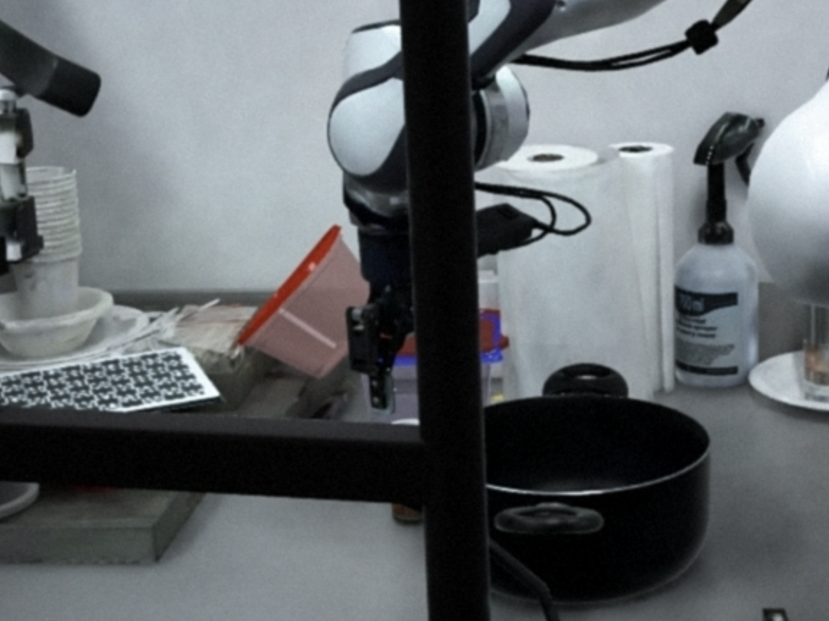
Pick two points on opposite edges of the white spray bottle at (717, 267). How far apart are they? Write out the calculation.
Actual size ≈ 31.3 cm
Edge pixels: (714, 389), (722, 115)
Size in the image = √((722 − 714)² + (389 − 115)²) = 274 px
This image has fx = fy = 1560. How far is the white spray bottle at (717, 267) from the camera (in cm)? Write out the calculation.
Depth = focal length × actual size / size in the image = 1560 × 31.3 / 274 = 178.2 cm
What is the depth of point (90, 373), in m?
1.587
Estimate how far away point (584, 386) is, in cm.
147.9
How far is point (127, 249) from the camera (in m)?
1.931
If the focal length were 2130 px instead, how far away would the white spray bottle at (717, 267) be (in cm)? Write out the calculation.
Depth = focal length × actual size / size in the image = 2130 × 31.3 / 274 = 243.3 cm
